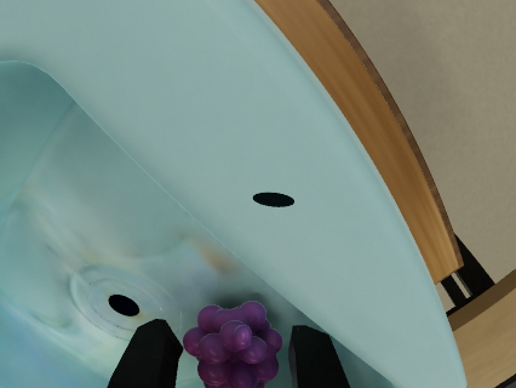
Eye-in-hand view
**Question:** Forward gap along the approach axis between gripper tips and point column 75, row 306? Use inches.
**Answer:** 0.6 inches.

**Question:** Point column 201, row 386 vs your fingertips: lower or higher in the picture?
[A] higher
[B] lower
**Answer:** B

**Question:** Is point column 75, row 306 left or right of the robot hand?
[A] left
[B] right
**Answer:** A

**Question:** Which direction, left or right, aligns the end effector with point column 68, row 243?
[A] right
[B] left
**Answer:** B

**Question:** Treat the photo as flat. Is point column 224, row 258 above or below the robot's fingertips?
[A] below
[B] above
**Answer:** B

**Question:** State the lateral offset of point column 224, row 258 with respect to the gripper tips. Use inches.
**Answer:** 0.1 inches left.

